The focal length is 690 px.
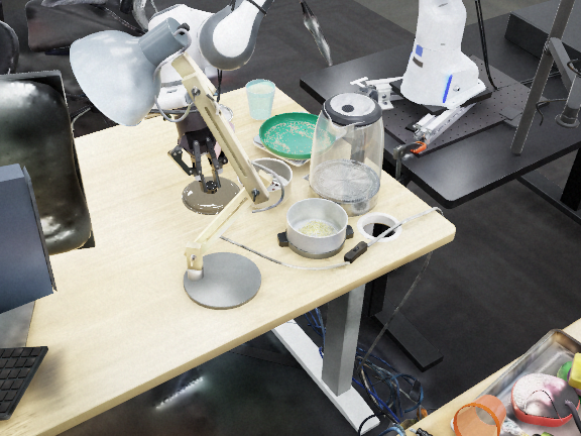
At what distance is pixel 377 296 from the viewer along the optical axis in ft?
7.17

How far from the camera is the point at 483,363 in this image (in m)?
2.19

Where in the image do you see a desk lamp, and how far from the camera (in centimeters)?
[123,78], 102.5 centimeters

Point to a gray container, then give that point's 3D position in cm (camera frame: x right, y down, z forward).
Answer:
(312, 206), at (4.5, -2.4, 144.9)

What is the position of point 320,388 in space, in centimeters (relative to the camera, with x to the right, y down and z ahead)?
(8.9, 51.2, 208.8)

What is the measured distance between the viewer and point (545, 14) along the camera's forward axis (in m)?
2.08

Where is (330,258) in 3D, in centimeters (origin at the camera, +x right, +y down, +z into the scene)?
(8.0, 8.2, 138.9)

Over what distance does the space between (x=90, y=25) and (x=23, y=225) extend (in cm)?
186.4

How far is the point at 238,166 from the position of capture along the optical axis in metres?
1.14

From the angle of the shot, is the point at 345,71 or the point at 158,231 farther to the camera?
the point at 345,71

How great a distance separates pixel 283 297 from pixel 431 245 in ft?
1.13

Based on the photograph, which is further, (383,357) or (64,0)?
(64,0)

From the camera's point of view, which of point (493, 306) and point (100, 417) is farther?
point (493, 306)

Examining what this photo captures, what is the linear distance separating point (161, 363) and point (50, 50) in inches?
69.74

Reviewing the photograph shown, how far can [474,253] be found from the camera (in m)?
2.58

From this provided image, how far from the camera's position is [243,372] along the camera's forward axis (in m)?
2.13

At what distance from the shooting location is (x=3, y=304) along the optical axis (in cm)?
112.6

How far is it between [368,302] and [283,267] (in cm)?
88.7

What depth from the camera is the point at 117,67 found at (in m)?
1.02

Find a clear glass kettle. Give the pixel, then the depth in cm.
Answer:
[348,140], 137.7 cm
